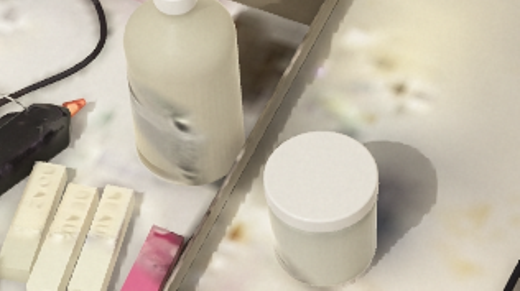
I'm curious how long the small jar is. 0.11 meters
Planning a pinch grasp: is the small jar narrower than the 0.1 meters finger gap? Reply YES or NO. YES
From the camera, how far is the squeeze bottle at (175, 92)? 1.92 meters
